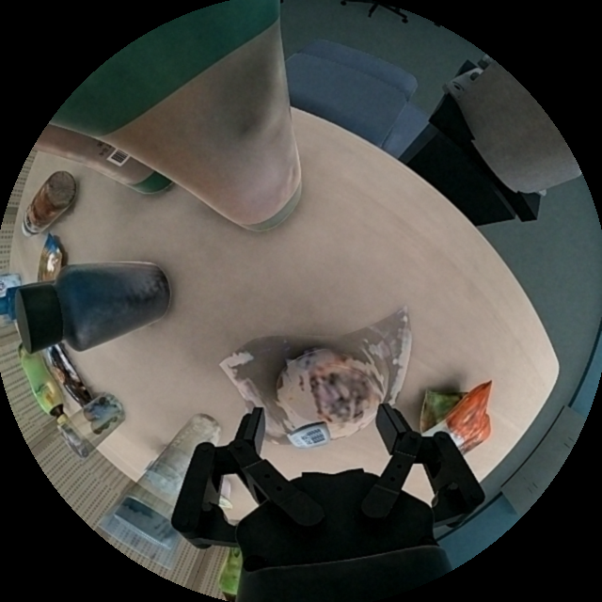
Distance to the clear jar at (107, 414) exceeds distance to the packaged brown bread at (321, 404) by how much? Answer in a sentence. -> Along the depth axis, the clear jar at (107, 414) lies beyond the packaged brown bread at (321, 404) by 31 millimetres.
Distance to the spot at (280, 277) exceeds distance to the dark container at (84, 292) by how much? Answer in a sentence. -> Along the depth axis, the spot at (280, 277) lies beyond the dark container at (84, 292) by 92 millimetres.
Distance to the spot at (505, 213) exceeds distance to the spot at (334, 483) by how much? Answer in a sentence. -> Along the depth axis, the spot at (505, 213) lies beyond the spot at (334, 483) by 87 millimetres.
Distance to the spot at (425, 379) exceeds distance to the spot at (218, 483) by how much? Answer in a sentence. -> Along the depth axis, the spot at (425, 379) lies beyond the spot at (218, 483) by 99 millimetres.
